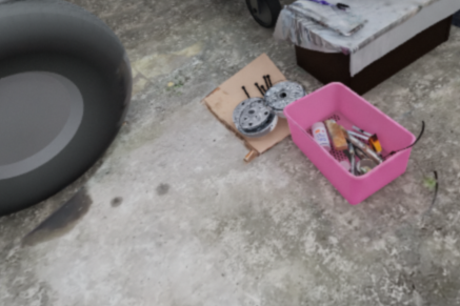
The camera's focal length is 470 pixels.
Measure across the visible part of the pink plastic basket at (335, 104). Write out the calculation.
Real size ≈ 33.3 cm
Edges: (311, 92), (391, 180)
Apparent size = √((391 - 311)² + (180 - 92)²) = 119 px
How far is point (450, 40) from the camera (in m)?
1.595
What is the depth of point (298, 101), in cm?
139.6
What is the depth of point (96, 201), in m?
1.473
